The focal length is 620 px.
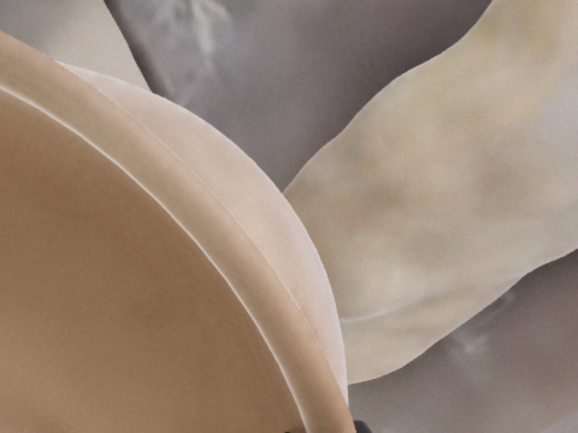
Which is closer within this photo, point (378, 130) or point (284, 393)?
point (284, 393)

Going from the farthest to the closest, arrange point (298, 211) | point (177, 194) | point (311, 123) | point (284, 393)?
point (311, 123), point (298, 211), point (284, 393), point (177, 194)

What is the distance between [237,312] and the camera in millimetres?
95

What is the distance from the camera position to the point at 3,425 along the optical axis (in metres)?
0.132

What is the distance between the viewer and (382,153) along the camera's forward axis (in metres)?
0.153

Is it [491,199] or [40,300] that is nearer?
[40,300]

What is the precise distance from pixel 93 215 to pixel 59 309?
0.023 meters

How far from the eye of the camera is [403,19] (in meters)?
0.218

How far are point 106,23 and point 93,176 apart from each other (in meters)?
0.187

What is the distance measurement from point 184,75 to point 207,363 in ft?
0.590

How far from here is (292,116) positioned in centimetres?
24.8

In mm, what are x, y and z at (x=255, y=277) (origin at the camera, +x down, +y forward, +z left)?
(7, 75, 4)

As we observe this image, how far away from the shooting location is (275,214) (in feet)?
0.347

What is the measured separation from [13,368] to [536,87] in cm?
12.3

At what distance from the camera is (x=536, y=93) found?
135 mm

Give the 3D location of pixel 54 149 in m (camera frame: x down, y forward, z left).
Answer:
(-0.010, 0.097, 0.036)

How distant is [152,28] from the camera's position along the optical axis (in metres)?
0.258
